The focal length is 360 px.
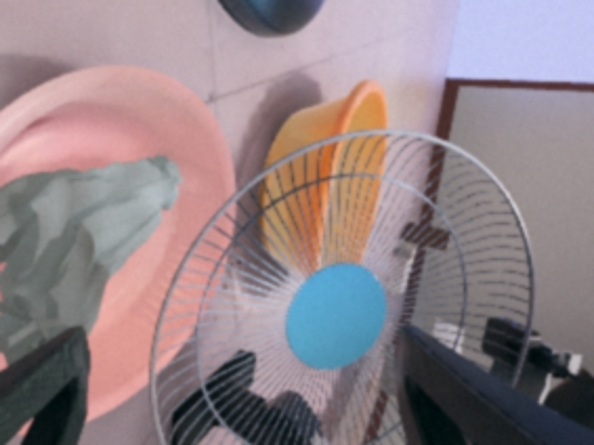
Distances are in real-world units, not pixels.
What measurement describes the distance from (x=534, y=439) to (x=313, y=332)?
29.5cm

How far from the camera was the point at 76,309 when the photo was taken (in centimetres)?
23.3

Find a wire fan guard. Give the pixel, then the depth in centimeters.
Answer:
(330, 309), 34.9 centimeters

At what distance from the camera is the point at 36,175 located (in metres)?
0.216

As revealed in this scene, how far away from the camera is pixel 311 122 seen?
572 millimetres

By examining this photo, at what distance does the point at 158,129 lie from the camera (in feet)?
1.052

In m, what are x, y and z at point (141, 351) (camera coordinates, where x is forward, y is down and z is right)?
(0.334, 0.120, -0.148)

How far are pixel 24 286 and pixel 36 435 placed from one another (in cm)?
16.5

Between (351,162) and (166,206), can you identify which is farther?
(351,162)

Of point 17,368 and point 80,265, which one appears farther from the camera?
point 80,265

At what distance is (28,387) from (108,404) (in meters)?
0.266

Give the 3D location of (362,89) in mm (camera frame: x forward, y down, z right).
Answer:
(550, -204, 94)

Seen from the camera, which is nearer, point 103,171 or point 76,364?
point 76,364

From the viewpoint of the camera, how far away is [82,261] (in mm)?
236

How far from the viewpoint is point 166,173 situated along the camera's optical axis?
12.63 inches

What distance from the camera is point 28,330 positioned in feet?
0.711

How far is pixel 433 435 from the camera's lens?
0.297 feet

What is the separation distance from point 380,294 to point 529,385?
184 mm

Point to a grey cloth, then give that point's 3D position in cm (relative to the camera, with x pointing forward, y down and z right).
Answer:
(74, 248), at (22.9, 1.8, -15.2)
